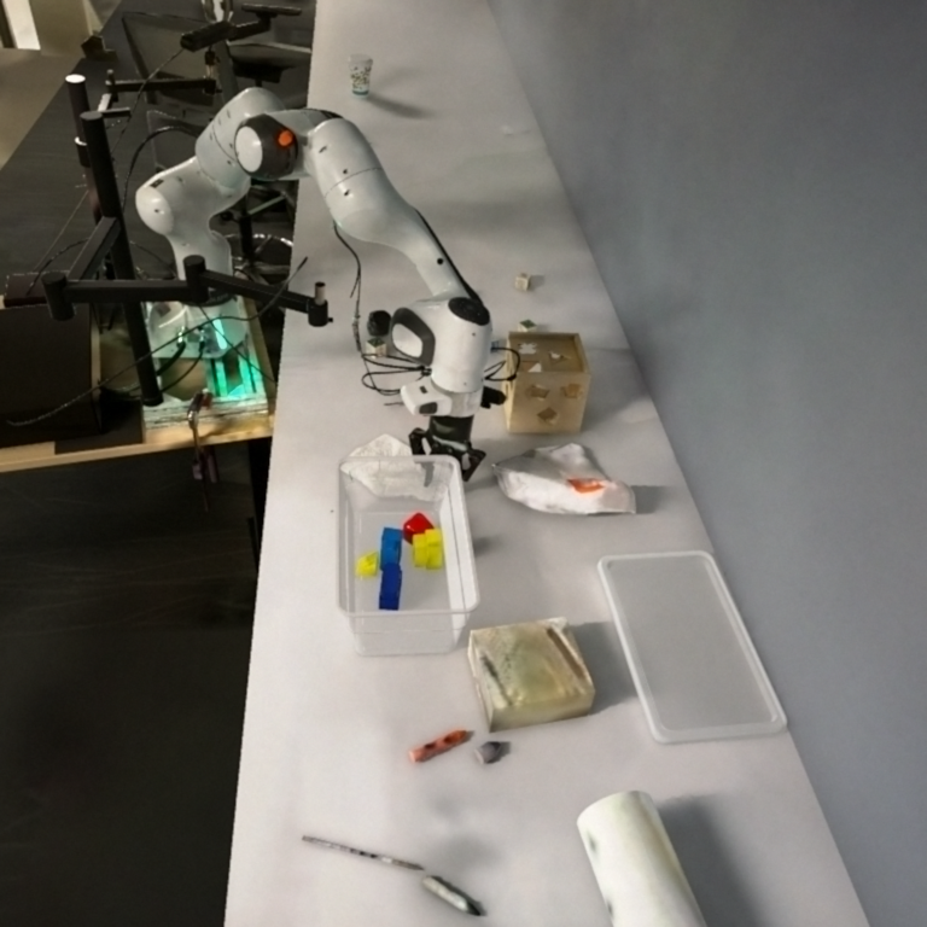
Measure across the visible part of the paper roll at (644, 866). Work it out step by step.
Real size ~ 9.6 cm
Endpoints: (600, 886), (675, 853)
Apparent size = sqrt((675 - 600)**2 + (886 - 853)**2) = 82 px
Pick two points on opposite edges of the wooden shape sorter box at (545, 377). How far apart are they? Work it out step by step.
Real size ~ 19.6 cm
Endpoints: (544, 431), (547, 332)
Apparent size = sqrt((547 - 544)**2 + (431 - 332)**2) = 99 px
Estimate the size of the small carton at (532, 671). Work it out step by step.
Real size ~ 15.6 cm
Endpoints: (475, 682), (584, 663)
Apparent size = sqrt((584 - 475)**2 + (682 - 663)**2) = 111 px
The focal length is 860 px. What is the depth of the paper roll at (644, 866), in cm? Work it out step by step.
Distance = focal length * real size / apparent size = 860 * 9.6 / 82 = 100.7 cm
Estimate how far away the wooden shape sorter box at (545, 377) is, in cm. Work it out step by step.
Distance = focal length * real size / apparent size = 860 * 19.6 / 99 = 170.3 cm
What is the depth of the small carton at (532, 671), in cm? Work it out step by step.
Distance = focal length * real size / apparent size = 860 * 15.6 / 111 = 120.9 cm
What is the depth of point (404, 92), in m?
3.008
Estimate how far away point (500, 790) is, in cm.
113.5
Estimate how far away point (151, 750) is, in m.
2.265
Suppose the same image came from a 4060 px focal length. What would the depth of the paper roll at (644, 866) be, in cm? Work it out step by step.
Distance = focal length * real size / apparent size = 4060 * 9.6 / 82 = 475.3 cm
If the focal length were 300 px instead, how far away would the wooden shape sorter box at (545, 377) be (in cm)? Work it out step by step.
Distance = focal length * real size / apparent size = 300 * 19.6 / 99 = 59.4 cm
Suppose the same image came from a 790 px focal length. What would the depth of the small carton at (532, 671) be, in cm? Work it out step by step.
Distance = focal length * real size / apparent size = 790 * 15.6 / 111 = 111.0 cm
